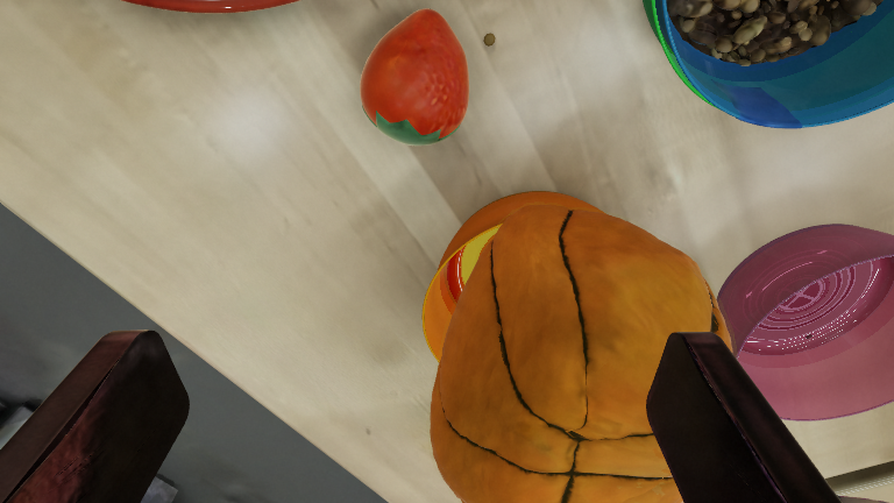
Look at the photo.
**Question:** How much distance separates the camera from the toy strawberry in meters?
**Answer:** 0.163 m

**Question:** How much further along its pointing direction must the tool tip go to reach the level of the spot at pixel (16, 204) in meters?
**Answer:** 0.143 m

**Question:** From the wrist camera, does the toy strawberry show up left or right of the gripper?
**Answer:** Left

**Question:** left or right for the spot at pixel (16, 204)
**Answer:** Left

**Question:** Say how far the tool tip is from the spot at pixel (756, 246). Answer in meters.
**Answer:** 0.243 m

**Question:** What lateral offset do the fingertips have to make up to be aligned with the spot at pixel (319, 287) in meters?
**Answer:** 0.070 m left

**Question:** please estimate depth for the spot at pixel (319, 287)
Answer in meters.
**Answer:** 0.269 m

